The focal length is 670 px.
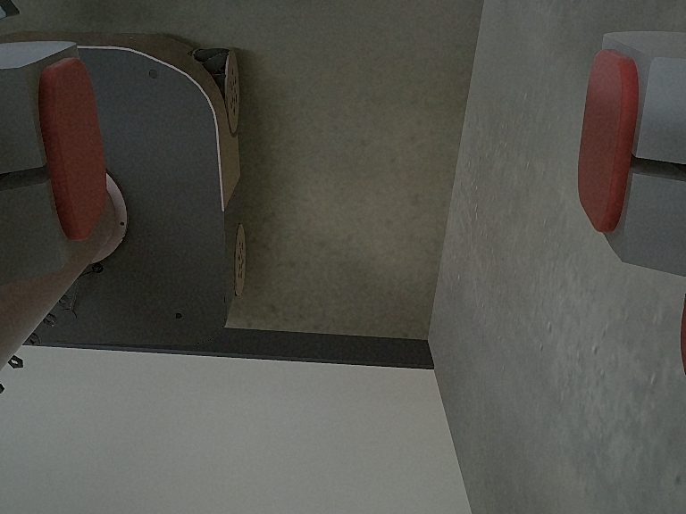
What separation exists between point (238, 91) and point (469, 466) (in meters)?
0.75

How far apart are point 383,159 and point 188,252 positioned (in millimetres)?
421

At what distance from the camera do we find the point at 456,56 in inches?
47.72

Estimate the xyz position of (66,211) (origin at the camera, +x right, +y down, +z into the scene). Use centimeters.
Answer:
(-4.7, -0.8, 11.5)

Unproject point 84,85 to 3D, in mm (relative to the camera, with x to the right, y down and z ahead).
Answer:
(-50, -33, 129)

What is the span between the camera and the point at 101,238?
1000 millimetres

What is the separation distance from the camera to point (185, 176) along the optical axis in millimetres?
1046

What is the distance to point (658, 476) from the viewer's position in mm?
510

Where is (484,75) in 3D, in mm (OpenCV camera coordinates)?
(237, -305, 1130)

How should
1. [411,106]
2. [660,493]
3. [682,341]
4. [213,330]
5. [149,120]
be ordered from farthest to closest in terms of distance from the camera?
[411,106], [213,330], [149,120], [660,493], [682,341]

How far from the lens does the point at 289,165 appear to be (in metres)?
1.29

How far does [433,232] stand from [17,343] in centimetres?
82.3

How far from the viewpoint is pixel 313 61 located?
121.4 cm

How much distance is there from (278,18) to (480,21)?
1.166 ft

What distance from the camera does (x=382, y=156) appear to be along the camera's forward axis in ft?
4.22

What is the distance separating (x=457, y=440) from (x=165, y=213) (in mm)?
606

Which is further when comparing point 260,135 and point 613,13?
point 260,135

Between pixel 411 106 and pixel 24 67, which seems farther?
pixel 411 106

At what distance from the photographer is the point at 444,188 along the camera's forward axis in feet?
4.30

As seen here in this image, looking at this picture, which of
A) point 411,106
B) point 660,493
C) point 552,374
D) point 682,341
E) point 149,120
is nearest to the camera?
point 682,341

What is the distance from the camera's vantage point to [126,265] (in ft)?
3.63

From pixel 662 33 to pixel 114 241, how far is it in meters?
1.03

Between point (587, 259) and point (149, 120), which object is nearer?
point (587, 259)
